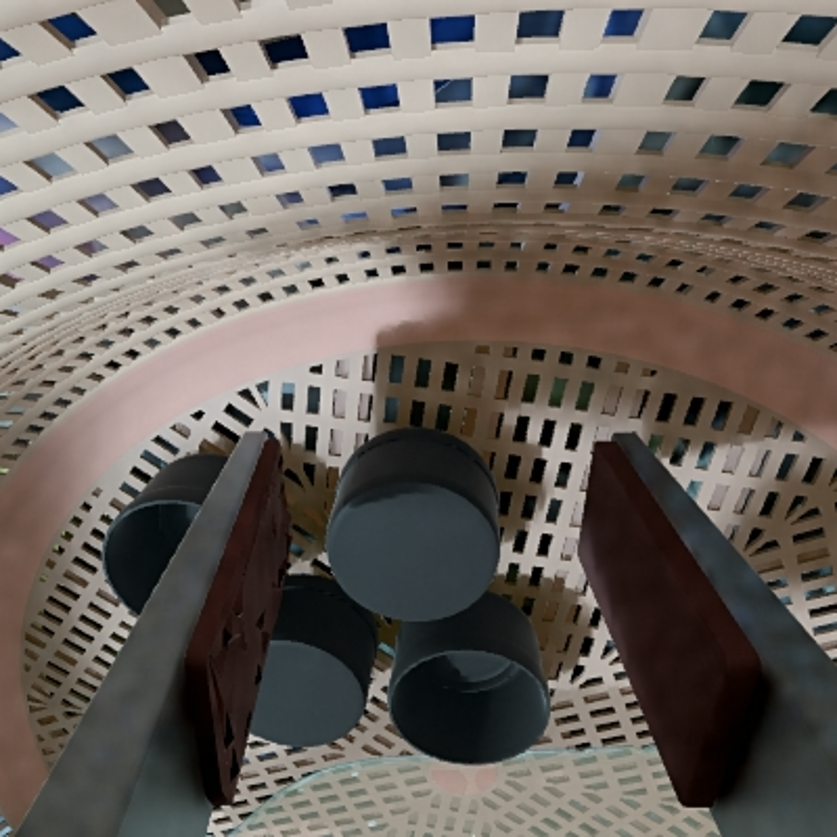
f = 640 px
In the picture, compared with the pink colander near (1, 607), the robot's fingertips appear higher.
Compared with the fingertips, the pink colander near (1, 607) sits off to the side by 4 inches left.
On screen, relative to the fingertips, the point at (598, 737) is lower.
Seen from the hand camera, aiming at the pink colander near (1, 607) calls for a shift down.
